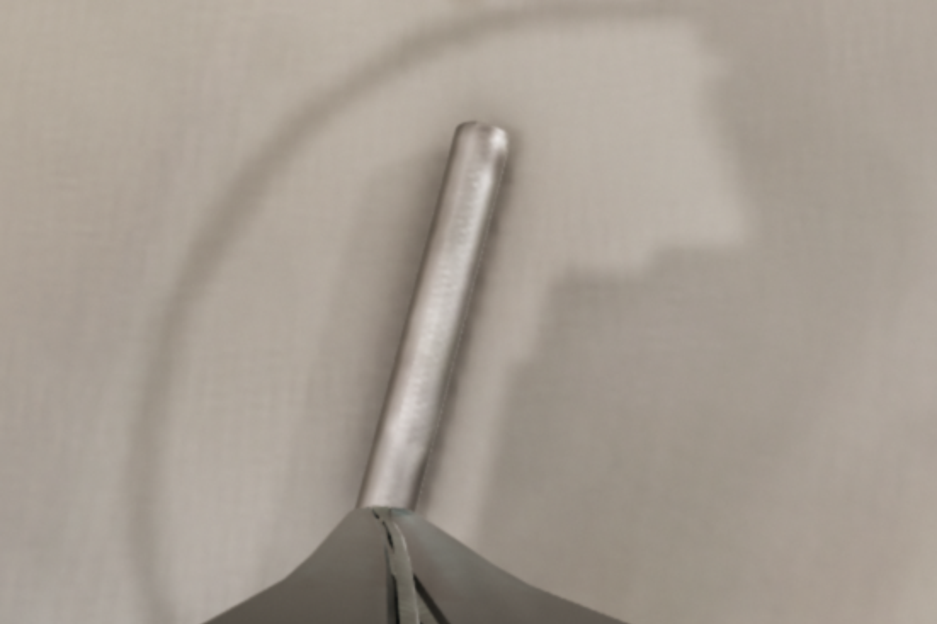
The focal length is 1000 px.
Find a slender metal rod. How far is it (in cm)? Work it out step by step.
Position in the image: (400, 422)
Edges: (406, 312), (462, 327)
Apparent size = sqrt((462 - 406)^2 + (327 - 312)^2) = 58 px
Physical size: about 1.1 cm
Depth = focal length * physical size / apparent size = 1000 * 1.1 / 58 = 19.0 cm
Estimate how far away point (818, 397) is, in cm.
19.1
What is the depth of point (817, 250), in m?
0.196
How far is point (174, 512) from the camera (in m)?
0.188
